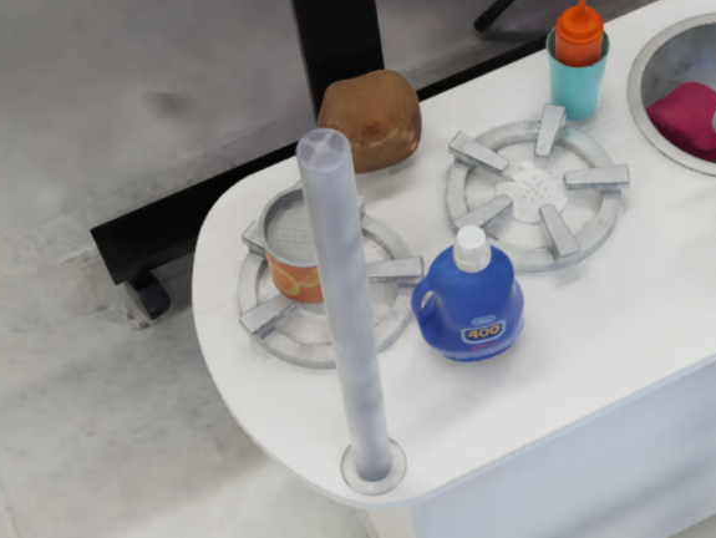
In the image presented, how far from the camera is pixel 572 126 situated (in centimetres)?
105.9

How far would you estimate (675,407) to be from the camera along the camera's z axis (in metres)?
1.010

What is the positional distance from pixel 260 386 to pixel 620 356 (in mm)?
255

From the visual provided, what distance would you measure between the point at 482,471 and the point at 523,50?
76.6 cm

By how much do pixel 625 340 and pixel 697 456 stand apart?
221mm

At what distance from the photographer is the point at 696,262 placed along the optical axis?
0.983 metres

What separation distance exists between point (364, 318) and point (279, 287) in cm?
24.1

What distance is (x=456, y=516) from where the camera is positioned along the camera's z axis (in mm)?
984

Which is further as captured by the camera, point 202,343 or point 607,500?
point 607,500

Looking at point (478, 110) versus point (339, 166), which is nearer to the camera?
point (339, 166)

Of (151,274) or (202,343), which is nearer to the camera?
(202,343)

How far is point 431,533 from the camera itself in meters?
0.989

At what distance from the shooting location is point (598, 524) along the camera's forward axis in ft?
3.764

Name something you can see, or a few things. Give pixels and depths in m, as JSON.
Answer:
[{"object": "blue bottle", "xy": [483, 321], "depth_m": 0.899}, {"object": "brown rounded cube", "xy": [396, 123], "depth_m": 1.000}]

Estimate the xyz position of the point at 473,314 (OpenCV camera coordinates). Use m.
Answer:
(0.076, 0.030, 0.893)

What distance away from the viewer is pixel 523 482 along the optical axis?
0.992 meters

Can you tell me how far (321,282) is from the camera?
70.7cm

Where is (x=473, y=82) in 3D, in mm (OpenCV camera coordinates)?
(93, -149, 1091)
